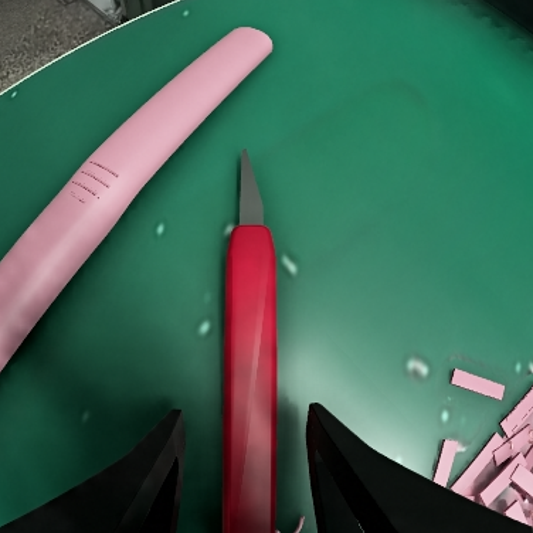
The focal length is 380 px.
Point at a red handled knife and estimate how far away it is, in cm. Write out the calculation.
Pixel: (250, 241)
Edges: (224, 352), (277, 352)
Span in pixels = 277 - 224 = 53 px
True span ≈ 1.7 cm
Depth = focal length * true span / span in pixels = 380 * 1.7 / 53 = 12.2 cm
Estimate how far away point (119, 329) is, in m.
0.126
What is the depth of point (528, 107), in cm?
18.7
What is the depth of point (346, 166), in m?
0.160
